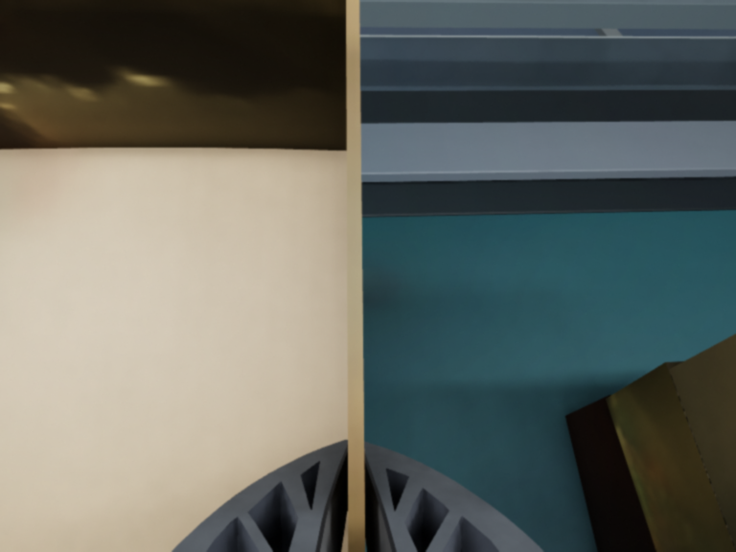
Q: Is the carton at pixel x=647, y=439 less than 5 inches away from the gripper tips or not?
(a) No (b) Yes
A: (a) No
Q: Left/right offset of the large brown carton at pixel x=588, y=446 with respect to the end effector?
(a) left 7.9 inches (b) right 7.9 inches
A: (b) right 7.9 inches
Q: How far forward along the gripper's pointing direction does the large brown carton at pixel x=588, y=446 sit relative to the gripper's fingertips?
(a) 6.0 inches (b) 2.3 inches (c) 3.7 inches (d) 9.7 inches
A: (d) 9.7 inches
